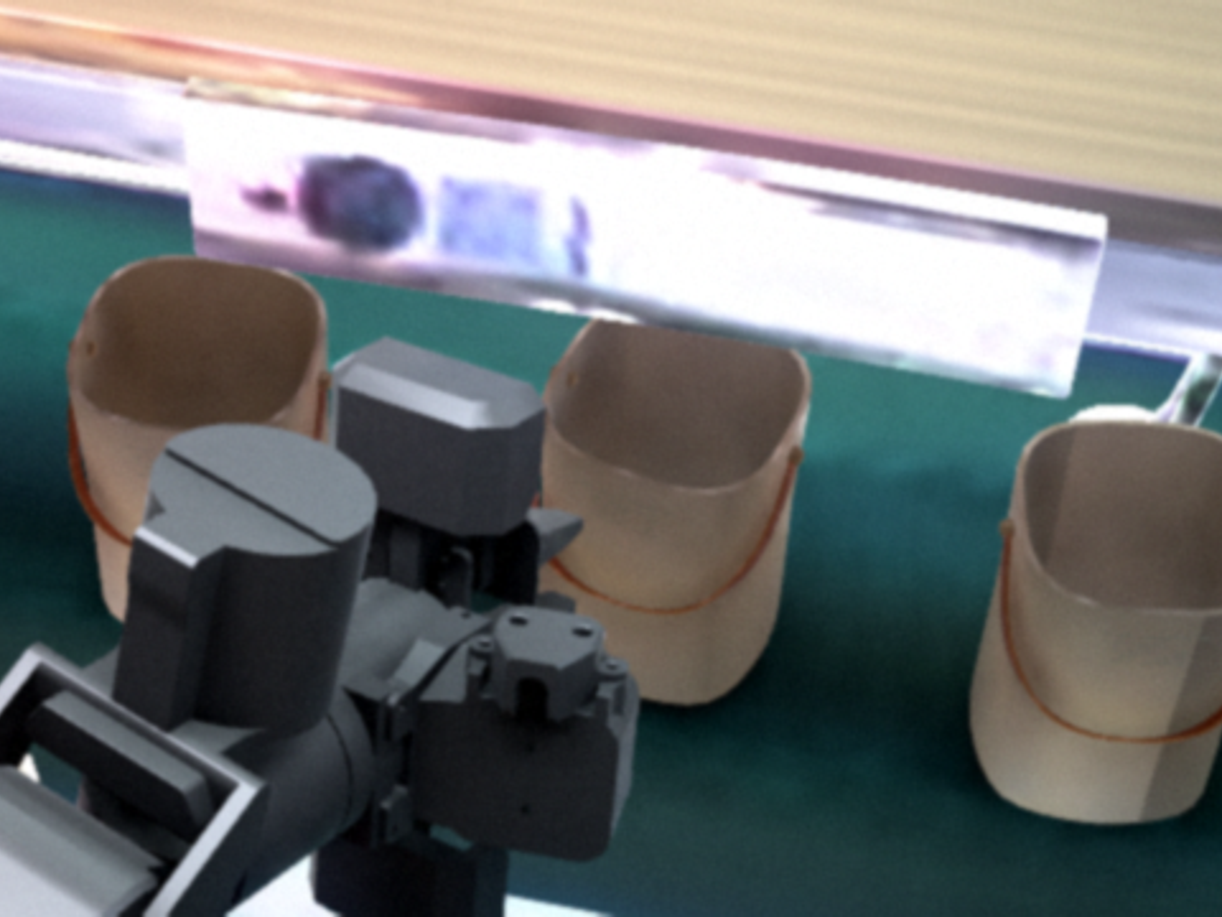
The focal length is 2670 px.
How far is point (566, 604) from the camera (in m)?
0.861
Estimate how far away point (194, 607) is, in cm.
64.6
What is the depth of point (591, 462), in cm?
109.0
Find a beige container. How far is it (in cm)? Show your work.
Location: (1174, 559)
Endpoints: (1091, 822), (1164, 422)
Apparent size = √((1164 − 1091)² + (822 − 422)²) = 407 px
True size ≈ 17.3 cm
Distance from the camera = focal length × true size ÷ apparent size = 2670 × 17.3 ÷ 407 = 113.5 cm
